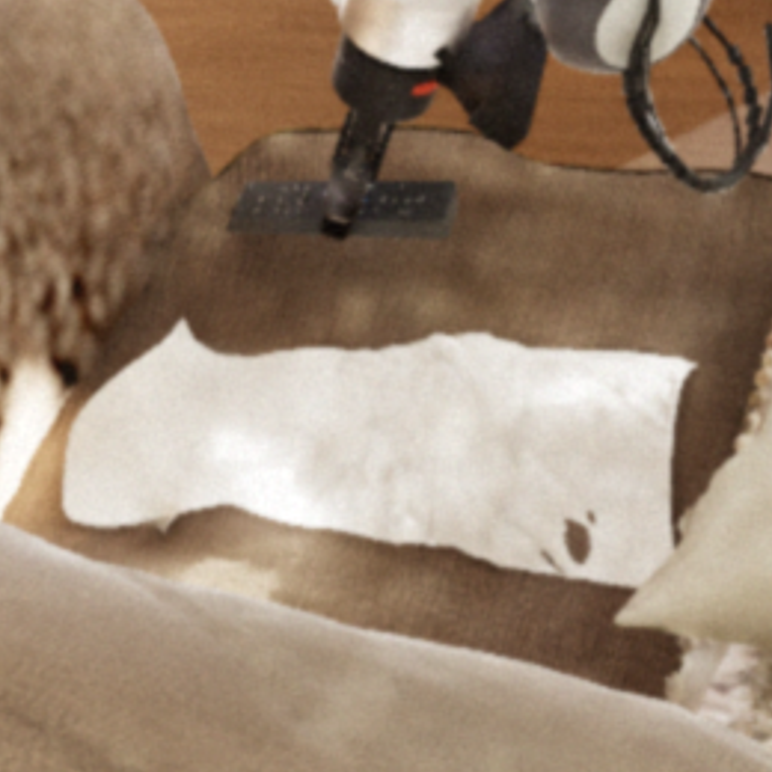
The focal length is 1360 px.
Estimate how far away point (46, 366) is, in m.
1.002
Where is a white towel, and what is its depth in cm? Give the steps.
Pixel: (310, 426)
Edges: (86, 406), (670, 472)
Size in the image = √((670 − 86)² + (472 − 406)²) = 588 px
Physical size ≈ 40.2 cm
Distance from the camera = focal length × physical size / size in the image = 1360 × 40.2 / 588 = 93.0 cm
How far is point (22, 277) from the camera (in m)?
0.973
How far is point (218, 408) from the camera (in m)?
0.971
